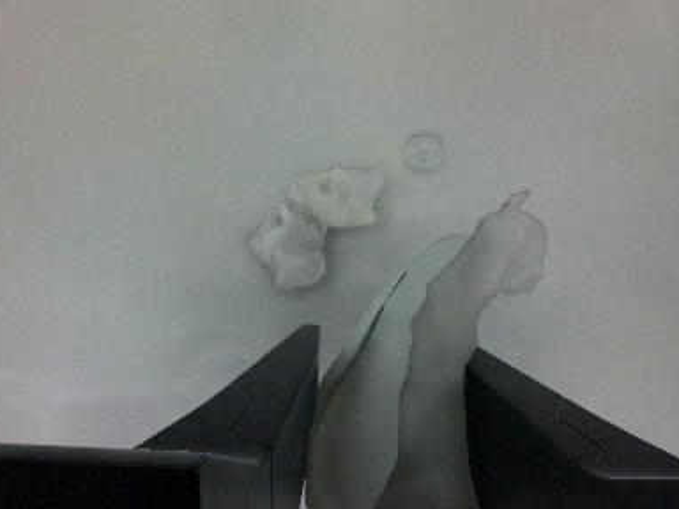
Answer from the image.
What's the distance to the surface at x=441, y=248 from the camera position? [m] 0.084 m
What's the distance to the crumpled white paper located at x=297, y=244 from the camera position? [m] 0.329 m
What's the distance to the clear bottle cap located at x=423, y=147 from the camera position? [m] 0.347 m
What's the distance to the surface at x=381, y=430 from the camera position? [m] 0.075 m
